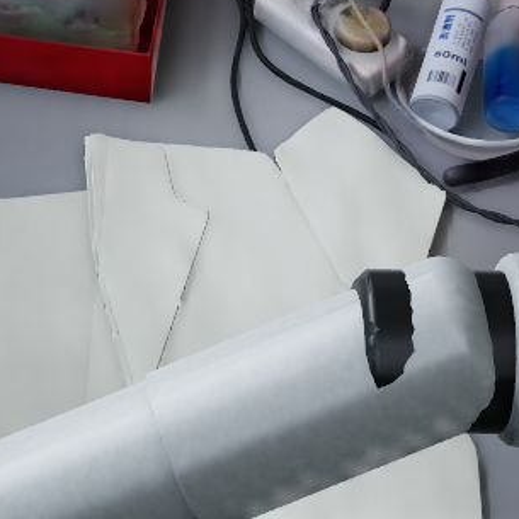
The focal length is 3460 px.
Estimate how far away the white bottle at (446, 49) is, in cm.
259.5
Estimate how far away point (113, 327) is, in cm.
241.2
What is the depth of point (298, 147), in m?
2.543
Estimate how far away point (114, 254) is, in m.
2.452
